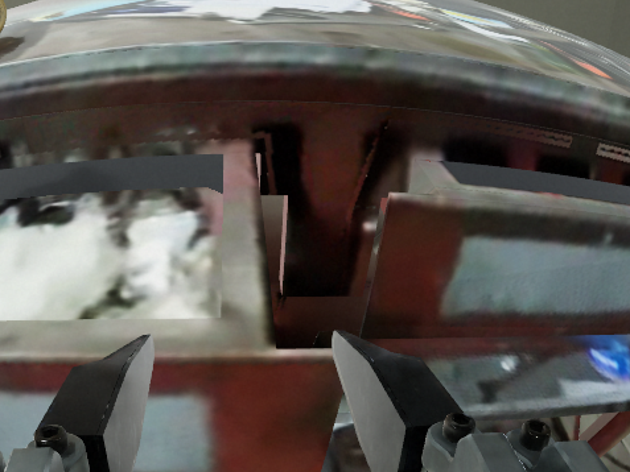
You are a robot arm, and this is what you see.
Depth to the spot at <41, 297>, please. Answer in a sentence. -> The spot at <41, 297> appears at a camera distance of 276 mm.
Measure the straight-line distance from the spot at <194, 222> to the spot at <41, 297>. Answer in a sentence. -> The spot at <194, 222> and the spot at <41, 297> are 127 mm apart.
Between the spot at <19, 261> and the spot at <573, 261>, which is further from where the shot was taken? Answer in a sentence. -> Of the spot at <573, 261> and the spot at <19, 261>, the one with the larger depth is the spot at <573, 261>.
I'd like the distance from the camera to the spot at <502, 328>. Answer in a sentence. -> The distance between the lens and the spot at <502, 328> is 389 mm.
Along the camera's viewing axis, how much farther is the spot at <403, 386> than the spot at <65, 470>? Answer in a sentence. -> How much farther the spot at <403, 386> is than the spot at <65, 470> from the camera: 34 mm.
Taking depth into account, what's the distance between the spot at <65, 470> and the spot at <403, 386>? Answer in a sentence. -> The straight-line distance between the spot at <65, 470> and the spot at <403, 386> is 63 mm.
